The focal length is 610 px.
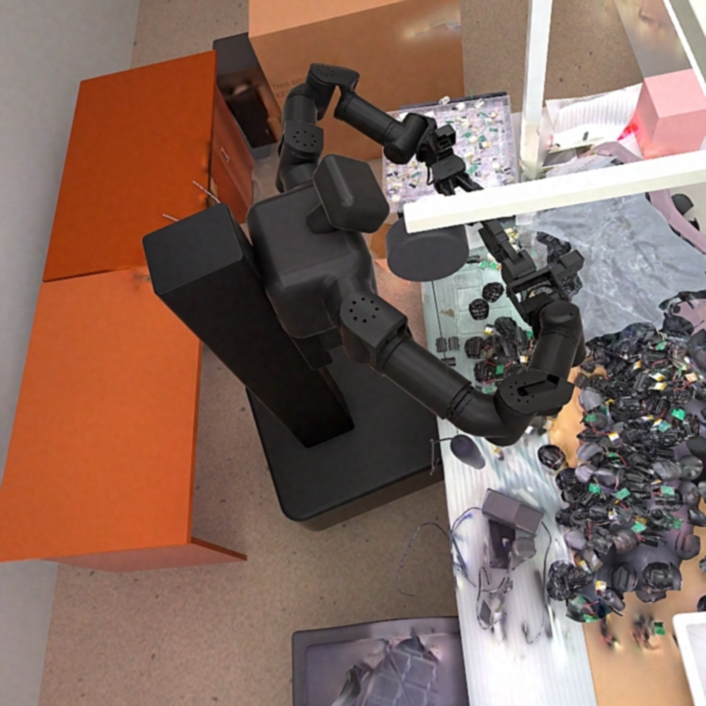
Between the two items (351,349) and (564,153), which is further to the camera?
(564,153)

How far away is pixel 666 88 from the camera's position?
5.243 ft

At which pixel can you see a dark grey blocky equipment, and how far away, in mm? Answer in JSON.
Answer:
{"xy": [525, 544], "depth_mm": 1277}

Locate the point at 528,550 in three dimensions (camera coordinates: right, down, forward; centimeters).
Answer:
(36.6, 41.2, 127.1)

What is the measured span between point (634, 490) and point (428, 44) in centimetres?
184.8

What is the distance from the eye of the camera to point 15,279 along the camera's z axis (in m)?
2.344

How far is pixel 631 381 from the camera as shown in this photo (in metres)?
1.380

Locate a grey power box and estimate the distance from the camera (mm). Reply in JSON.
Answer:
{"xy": [522, 519], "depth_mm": 1341}

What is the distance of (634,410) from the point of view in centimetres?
136.5

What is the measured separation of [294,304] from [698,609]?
1.015 m

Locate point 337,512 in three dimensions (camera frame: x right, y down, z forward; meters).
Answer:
(-0.049, 0.517, 1.973)

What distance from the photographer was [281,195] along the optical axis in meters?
1.253

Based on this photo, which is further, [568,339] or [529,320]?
[529,320]

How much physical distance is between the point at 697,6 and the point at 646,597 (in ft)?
3.672

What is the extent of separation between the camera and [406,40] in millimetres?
2329

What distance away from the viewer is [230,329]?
1.276 m

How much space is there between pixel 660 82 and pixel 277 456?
155.7 centimetres

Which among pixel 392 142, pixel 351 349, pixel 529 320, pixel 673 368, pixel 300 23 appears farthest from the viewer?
pixel 300 23

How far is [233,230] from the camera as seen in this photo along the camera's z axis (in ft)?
3.722
